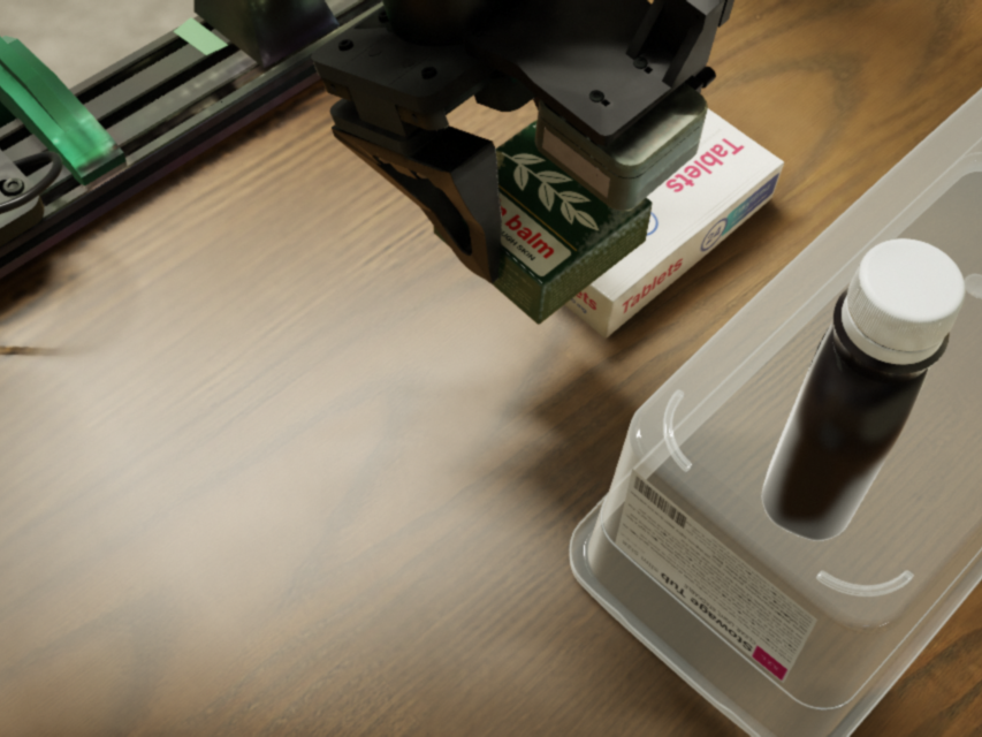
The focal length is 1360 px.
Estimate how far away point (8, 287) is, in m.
0.609
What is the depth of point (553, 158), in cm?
44.1
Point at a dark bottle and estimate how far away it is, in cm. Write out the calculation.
Location: (839, 445)
Opposite edges: (795, 400), (894, 443)
Apparent size = √((894 − 795)² + (443 − 400)²) = 108 px
True size ≈ 3.1 cm
Depth = focal length × true size ÷ apparent size = 1360 × 3.1 ÷ 108 = 39.0 cm
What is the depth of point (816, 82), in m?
0.708
